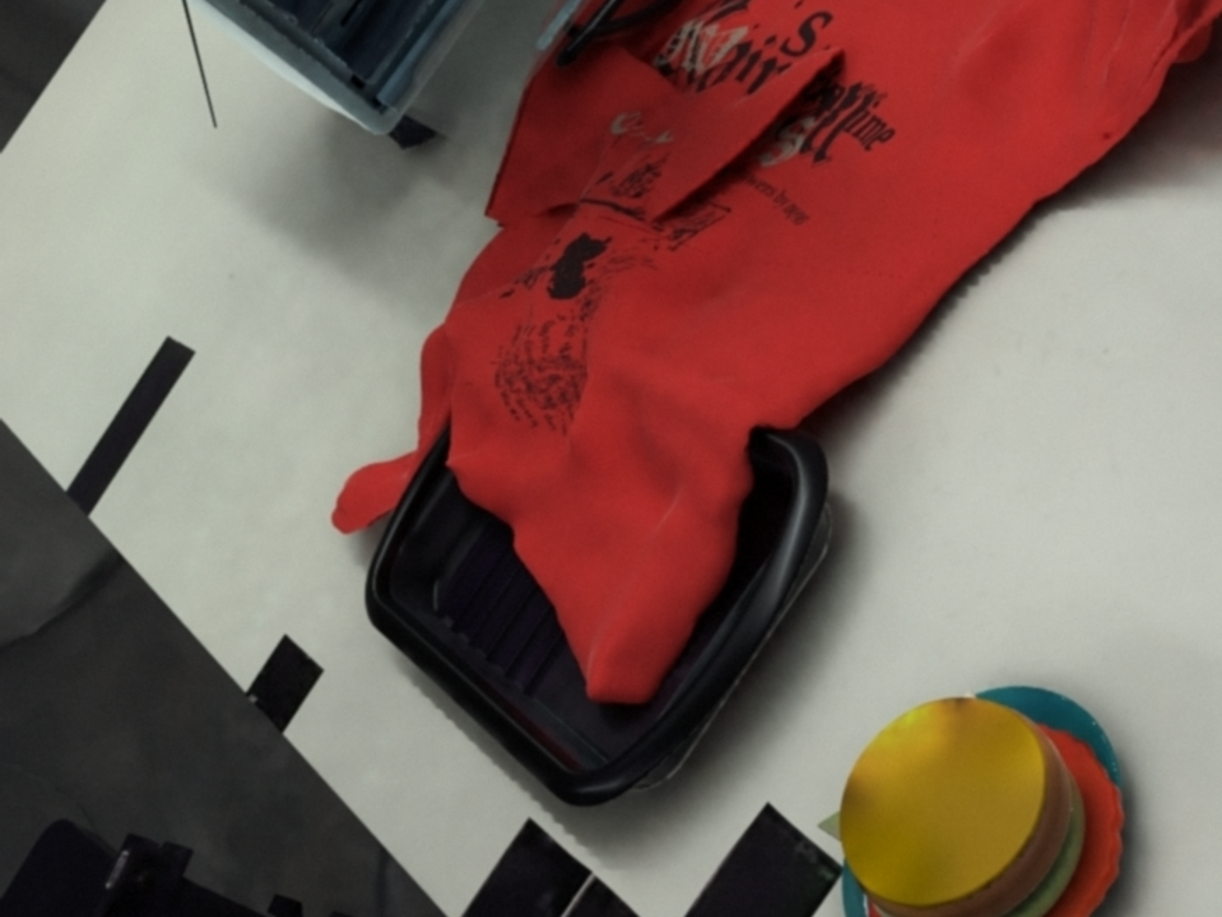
The yellow disc at pixel (980, 803) is approximately six centimetres in width.
The estimated depth of the brown disc at pixel (1007, 884) from the camera is fifty-five centimetres.
The depth at the yellow disc at pixel (980, 803) is fifty-seven centimetres.
